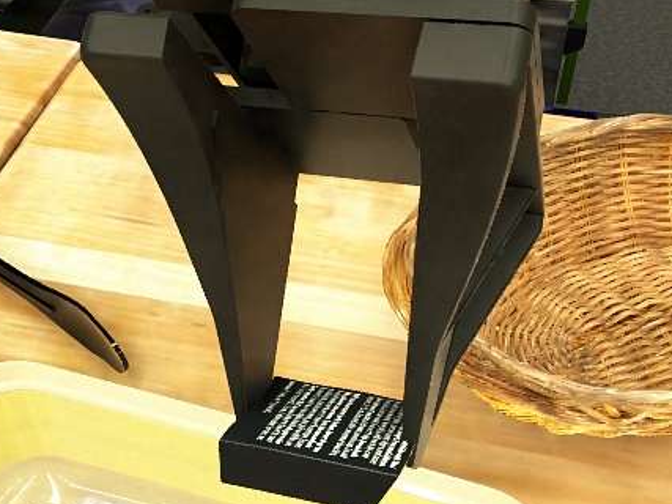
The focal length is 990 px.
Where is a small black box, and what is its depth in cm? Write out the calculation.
Pixel: (301, 448)
Opposite edges: (231, 424), (407, 462)
Span in the image = √((407 − 231)² + (462 − 424)²) = 180 px
Actual span ≈ 4.7 cm
Depth = focal length × actual span ÷ span in the image = 990 × 4.7 ÷ 180 = 25.9 cm
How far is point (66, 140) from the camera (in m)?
0.59
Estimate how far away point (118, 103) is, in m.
0.22
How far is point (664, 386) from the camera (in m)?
0.42
